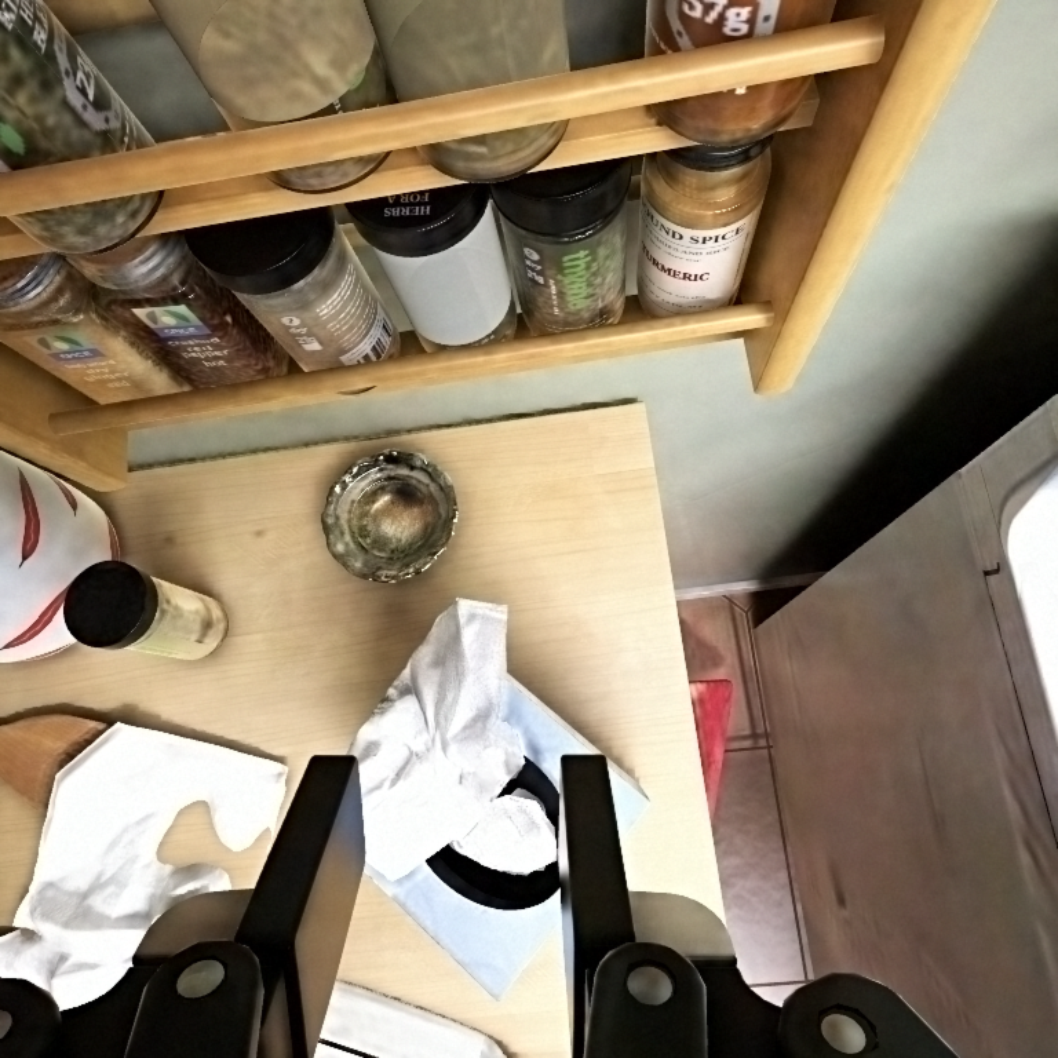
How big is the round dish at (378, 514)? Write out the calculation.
Real span ~ 9.2 cm
Edges: (341, 564), (439, 467)
Span in the image = sqrt((439 - 341)**2 + (564 - 467)**2) = 138 px
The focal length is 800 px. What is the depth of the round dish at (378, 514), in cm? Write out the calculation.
Distance from the camera = focal length * real span / span in the image = 800 * 9.2 / 138 = 53.3 cm
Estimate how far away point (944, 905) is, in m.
0.69
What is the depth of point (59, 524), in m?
0.51
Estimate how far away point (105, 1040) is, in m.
0.08
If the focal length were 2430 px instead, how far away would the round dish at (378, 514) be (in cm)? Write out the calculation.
Distance from the camera = focal length * real span / span in the image = 2430 * 9.2 / 138 = 162.0 cm
